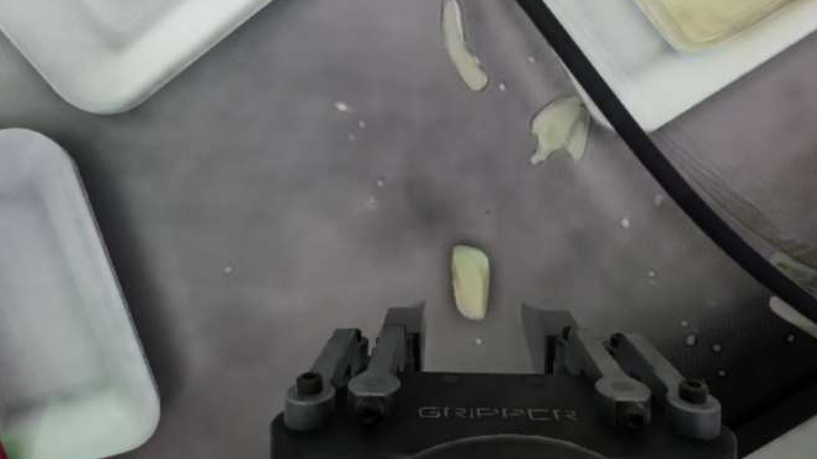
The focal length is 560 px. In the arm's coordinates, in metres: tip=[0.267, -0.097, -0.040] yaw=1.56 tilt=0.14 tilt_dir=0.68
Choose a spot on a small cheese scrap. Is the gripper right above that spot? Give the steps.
Small cheese scrap: pixel (473, 260)
Where the gripper would land: (464, 272)
Error right in the image ~ 0.005 m
Error up in the image ~ 0.006 m
Image right, in the arm's axes = (cos(yaw), sin(yaw)) = (cos(1.56), sin(1.56)) = (0.011, 1.000)
Image up, in the arm's axes = (-sin(yaw), cos(yaw)) = (-1.000, 0.011)
Move = error right * image right + error up * image up = 0.005 * (0.011, 1.000) + 0.006 * (-1.000, 0.011) = (-0.006, 0.005) m
New position = tip + move = (0.267, -0.097) + (-0.006, 0.005) = (0.261, -0.092) m
Distance to move = sqrt((-0.006)**2 + 0.005**2) = 0.008 m
Lined up (within 0.02 m)? 0.008 < 0.02, so yes
